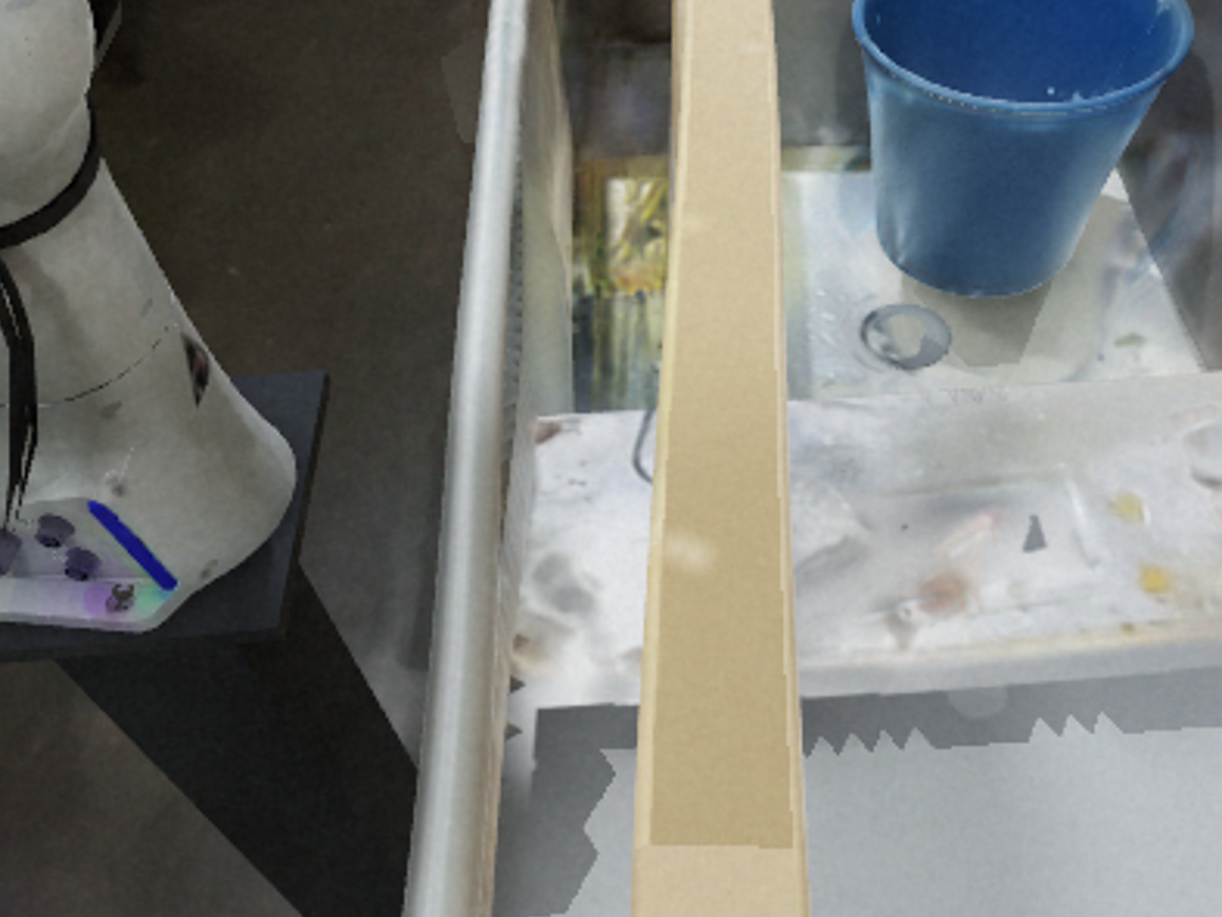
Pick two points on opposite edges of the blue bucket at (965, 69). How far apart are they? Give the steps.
Physical span ~ 26.6 cm
Edges: (852, 20), (1112, 170)
Apparent span = sqrt((1112 - 852)**2 + (170 - 20)**2) = 300 px
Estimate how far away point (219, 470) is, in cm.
64.6
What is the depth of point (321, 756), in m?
0.874
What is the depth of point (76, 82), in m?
0.426
